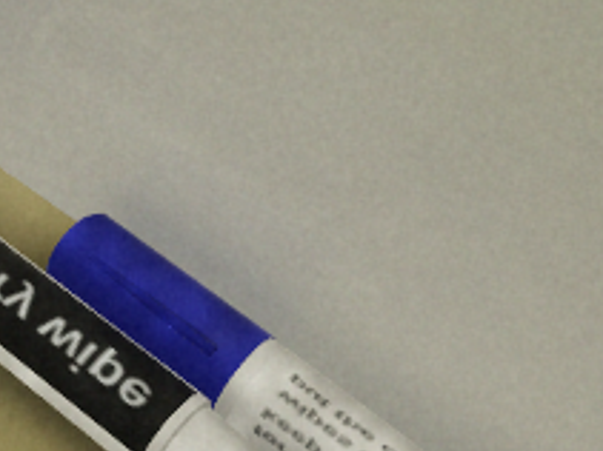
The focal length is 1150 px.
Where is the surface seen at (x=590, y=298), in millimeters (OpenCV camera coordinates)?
(39, 10, 162)

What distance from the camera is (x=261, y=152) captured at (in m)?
0.183

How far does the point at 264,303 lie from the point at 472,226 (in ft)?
0.175

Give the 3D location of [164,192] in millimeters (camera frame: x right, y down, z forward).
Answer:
(-25, -6, 204)

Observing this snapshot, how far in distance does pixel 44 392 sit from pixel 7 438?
12 millimetres

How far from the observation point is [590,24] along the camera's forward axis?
0.448ft

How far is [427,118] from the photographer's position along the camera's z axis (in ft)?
0.521

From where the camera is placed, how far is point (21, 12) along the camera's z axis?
0.196 m

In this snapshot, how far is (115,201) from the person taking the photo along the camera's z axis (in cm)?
21.5

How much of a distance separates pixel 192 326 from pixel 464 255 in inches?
2.01

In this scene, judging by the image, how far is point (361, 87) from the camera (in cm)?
16.2

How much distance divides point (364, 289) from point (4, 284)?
2.44 inches

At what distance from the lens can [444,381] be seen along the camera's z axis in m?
0.192

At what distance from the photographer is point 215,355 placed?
19.5 cm

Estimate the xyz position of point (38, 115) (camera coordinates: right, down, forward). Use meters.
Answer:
(-0.049, -0.021, 0.213)

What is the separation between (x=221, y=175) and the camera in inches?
7.56
